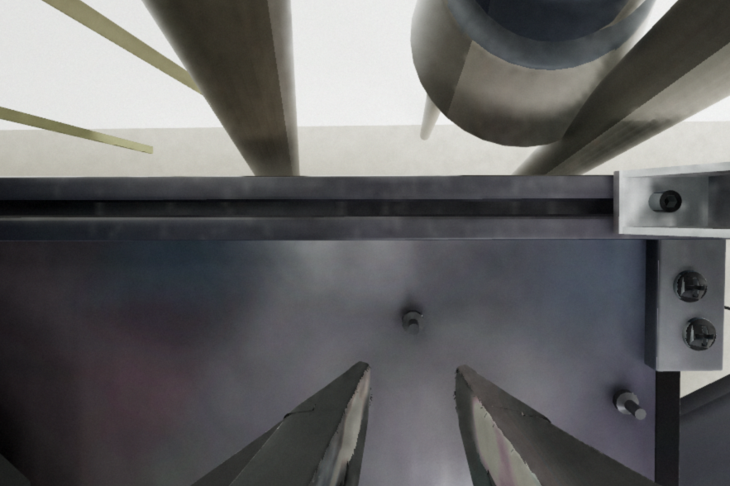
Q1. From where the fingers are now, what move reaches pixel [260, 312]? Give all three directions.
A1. I'd say 5.5 centimetres to the left, 0.9 centimetres up and 3.7 centimetres forward.

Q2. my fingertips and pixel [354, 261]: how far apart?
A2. 5.1 centimetres in a straight line.

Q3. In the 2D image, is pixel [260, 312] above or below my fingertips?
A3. Pixel [260, 312] appears above the fingertips in the 2D image.

